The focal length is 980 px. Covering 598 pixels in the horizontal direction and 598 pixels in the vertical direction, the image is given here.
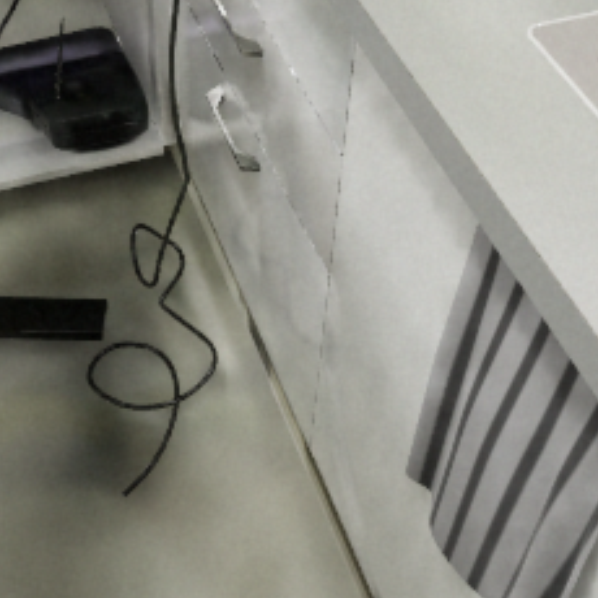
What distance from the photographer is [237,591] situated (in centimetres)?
141.7

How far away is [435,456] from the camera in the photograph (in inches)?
36.97

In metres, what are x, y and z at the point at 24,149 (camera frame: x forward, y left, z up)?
(1.776, 0.499, 0.273)

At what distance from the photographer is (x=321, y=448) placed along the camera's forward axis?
1.368 meters

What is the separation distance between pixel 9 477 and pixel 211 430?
0.305 m

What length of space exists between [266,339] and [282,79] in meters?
0.525

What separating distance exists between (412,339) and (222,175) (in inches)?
26.31

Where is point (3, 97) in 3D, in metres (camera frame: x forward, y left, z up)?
(1.800, 0.547, 0.374)

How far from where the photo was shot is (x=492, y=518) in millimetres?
829

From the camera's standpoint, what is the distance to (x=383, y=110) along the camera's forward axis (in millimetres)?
838

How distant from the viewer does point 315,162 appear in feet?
3.462

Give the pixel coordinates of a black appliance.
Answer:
(102, 115)

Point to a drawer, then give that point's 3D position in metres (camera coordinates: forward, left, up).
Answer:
[219, 172], at (1.525, 0.124, 0.198)

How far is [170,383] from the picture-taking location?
1612 millimetres

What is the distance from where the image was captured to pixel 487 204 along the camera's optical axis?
65.0 centimetres

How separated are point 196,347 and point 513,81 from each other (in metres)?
1.035

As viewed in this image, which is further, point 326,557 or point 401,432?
point 326,557
